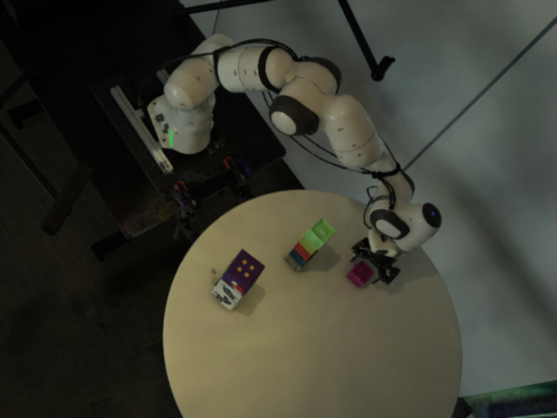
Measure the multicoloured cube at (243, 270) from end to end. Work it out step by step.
Physical size ≈ 10.0 cm
Edges: (230, 287), (254, 257)
Size in pixels = √((254 − 230)² + (287 − 257)²) = 38 px
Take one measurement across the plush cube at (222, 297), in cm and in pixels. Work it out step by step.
Physical size ≈ 8.3 cm
Edges: (213, 287), (233, 308)
Size in pixels = √((233 − 213)² + (308 − 287)²) = 29 px
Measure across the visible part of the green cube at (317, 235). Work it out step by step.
Physical size ≈ 7.5 cm
Edges: (310, 243), (329, 224)
Size in pixels = √((329 − 310)² + (243 − 224)²) = 27 px
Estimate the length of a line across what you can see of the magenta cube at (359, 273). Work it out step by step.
Physical size ≈ 7.3 cm
Edges: (352, 282), (368, 265)
Size in pixels = √((368 − 352)² + (282 − 265)²) = 23 px
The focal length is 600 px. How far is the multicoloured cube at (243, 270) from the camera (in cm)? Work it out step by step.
Distance from the camera = focal length × physical size / size in pixels = 600 × 10.0 / 38 = 157.9 cm
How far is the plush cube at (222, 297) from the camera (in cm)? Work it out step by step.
Distance from the camera = focal length × physical size / size in pixels = 600 × 8.3 / 29 = 171.7 cm
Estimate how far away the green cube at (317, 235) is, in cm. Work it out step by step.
Distance from the camera = focal length × physical size / size in pixels = 600 × 7.5 / 27 = 166.7 cm
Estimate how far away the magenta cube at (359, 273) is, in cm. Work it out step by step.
Distance from the camera = focal length × physical size / size in pixels = 600 × 7.3 / 23 = 190.4 cm
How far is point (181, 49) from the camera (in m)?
2.04
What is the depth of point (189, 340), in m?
1.65
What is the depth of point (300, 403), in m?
1.66
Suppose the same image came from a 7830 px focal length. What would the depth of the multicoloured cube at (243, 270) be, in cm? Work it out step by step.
Distance from the camera = focal length × physical size / size in pixels = 7830 × 10.0 / 38 = 2060.5 cm
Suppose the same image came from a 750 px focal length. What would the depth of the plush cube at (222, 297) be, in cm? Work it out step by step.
Distance from the camera = focal length × physical size / size in pixels = 750 × 8.3 / 29 = 214.7 cm
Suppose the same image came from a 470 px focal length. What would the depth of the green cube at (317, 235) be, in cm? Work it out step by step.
Distance from the camera = focal length × physical size / size in pixels = 470 × 7.5 / 27 = 130.6 cm
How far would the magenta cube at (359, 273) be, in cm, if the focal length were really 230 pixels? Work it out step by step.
Distance from the camera = focal length × physical size / size in pixels = 230 × 7.3 / 23 = 73.0 cm
